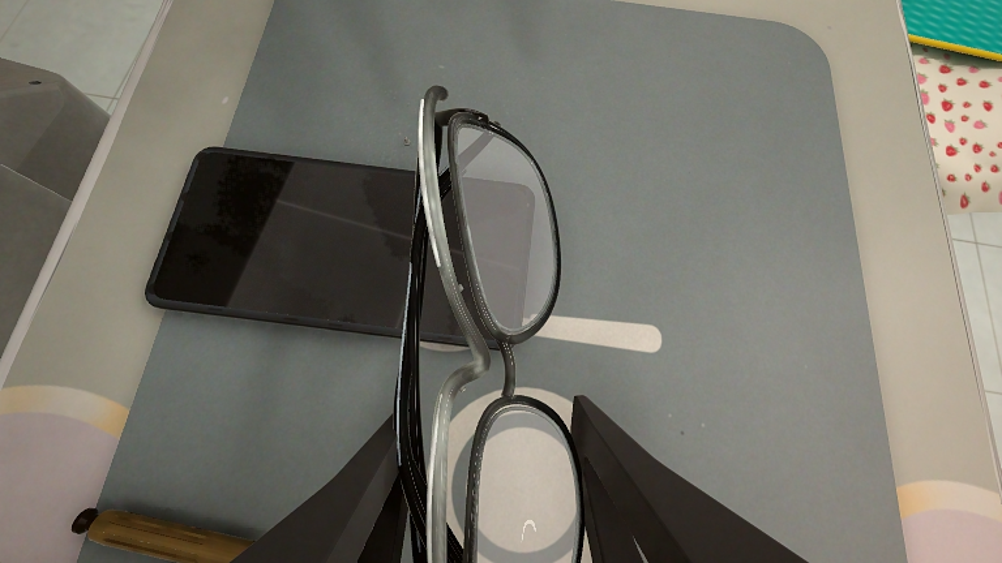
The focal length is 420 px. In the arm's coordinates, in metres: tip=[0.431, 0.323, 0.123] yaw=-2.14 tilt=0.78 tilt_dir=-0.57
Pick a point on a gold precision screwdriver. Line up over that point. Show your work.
Gold precision screwdriver: pixel (120, 532)
Spot straight below the gripper: (490, 418)
Offset right in the image ≈ -0.124 m
Offset up in the image ≈ -0.033 m
Image right, in the arm's axes = (cos(yaw), sin(yaw)) = (cos(-2.14), sin(-2.14)) = (-0.539, -0.842)
Image up, in the arm's axes = (-sin(yaw), cos(yaw)) = (0.842, -0.539)
Move = offset right × image right + offset up × image up = -0.124 × (-0.539, -0.842) + (-0.033) × (0.842, -0.539) = (0.039, 0.122) m
New position = tip + move = (0.431, 0.323) + (0.039, 0.122) = (0.470, 0.445) m
Distance to move = √(0.039² + 0.122²) = 0.128 m
Lined up before the move (within 0.02 m)? 0.128 ≥ 0.02, so no
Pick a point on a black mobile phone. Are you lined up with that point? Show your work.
Black mobile phone: pixel (317, 270)
Spot straight below the gripper: (490, 418)
Offset right in the image ≈ -0.069 m
Offset up in the image ≈ 0.060 m
Image right, in the arm's axes = (cos(yaw), sin(yaw)) = (cos(-2.14), sin(-2.14)) = (-0.539, -0.842)
Image up, in the arm's axes = (-sin(yaw), cos(yaw)) = (0.842, -0.539)
Move = offset right × image right + offset up × image up = -0.069 × (-0.539, -0.842) + 0.060 × (0.842, -0.539) = (0.088, 0.026) m
New position = tip + move = (0.431, 0.323) + (0.088, 0.026) = (0.519, 0.349) m
Distance to move = √(0.088² + 0.026²) = 0.092 m
Lined up (within 0.02 m)? 0.092 ≥ 0.02, so no
